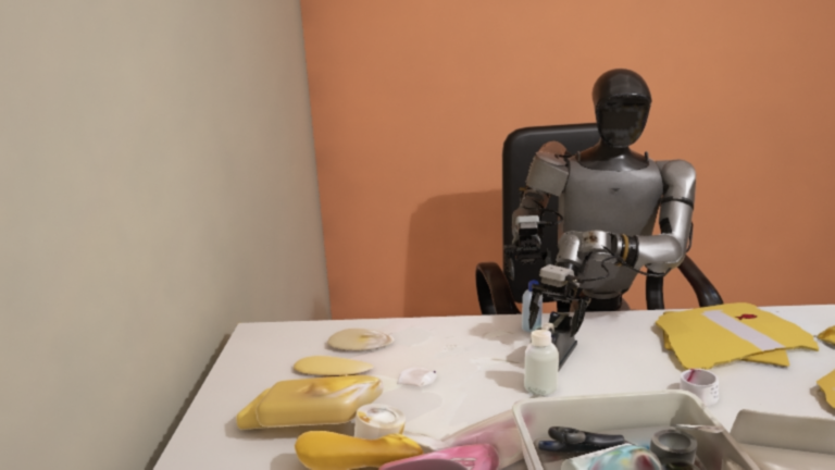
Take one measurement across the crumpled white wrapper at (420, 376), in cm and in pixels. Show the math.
Actual span: about 7.1 cm
Endpoints: (399, 374), (435, 378)
Span in pixels = sqrt((435 - 399)^2 + (378 - 374)^2) = 36 px
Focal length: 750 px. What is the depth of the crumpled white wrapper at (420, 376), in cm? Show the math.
Distance = focal length * actual span / span in pixels = 750 * 7.1 / 36 = 147.9 cm
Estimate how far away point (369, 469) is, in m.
1.166
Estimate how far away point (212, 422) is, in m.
1.312
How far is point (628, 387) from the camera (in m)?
1.349
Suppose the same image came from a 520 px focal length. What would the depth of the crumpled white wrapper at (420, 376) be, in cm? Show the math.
Distance = focal length * actual span / span in pixels = 520 * 7.1 / 36 = 102.6 cm
